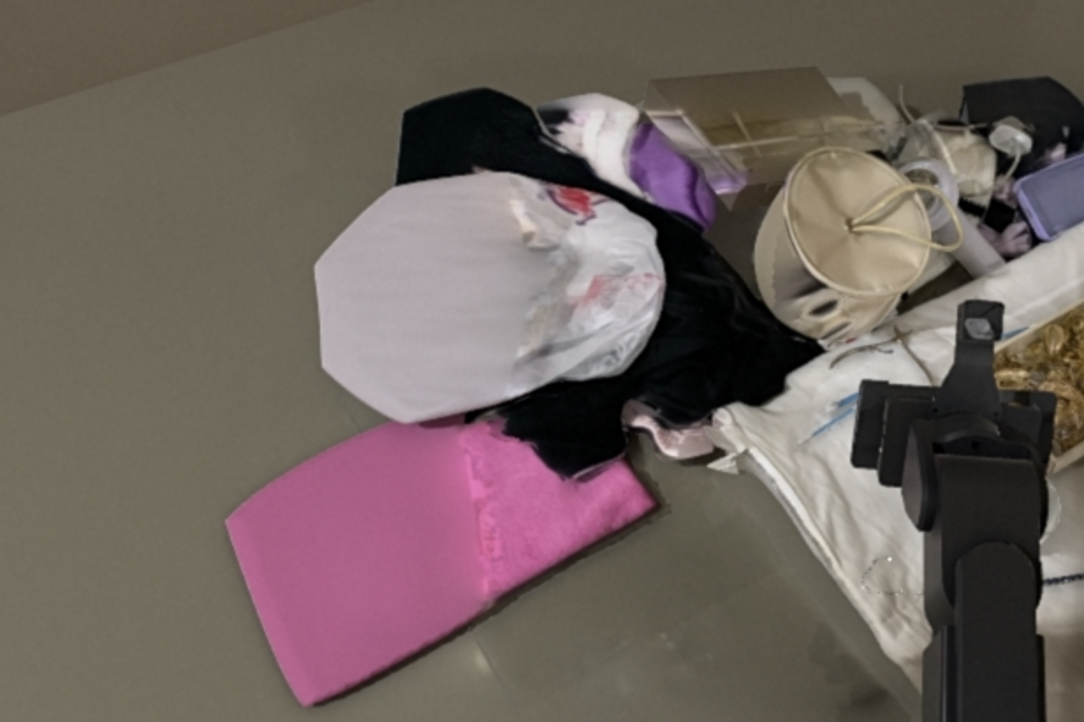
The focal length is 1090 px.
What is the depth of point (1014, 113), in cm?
115.7
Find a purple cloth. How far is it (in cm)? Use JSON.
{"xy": [673, 191], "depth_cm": 103.1}
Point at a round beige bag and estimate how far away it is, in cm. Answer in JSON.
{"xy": [817, 286], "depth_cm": 92.2}
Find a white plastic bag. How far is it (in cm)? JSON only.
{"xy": [586, 282], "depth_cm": 94.9}
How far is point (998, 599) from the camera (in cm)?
60.2
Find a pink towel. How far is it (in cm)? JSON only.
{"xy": [324, 564], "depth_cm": 88.2}
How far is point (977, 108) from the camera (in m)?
1.15
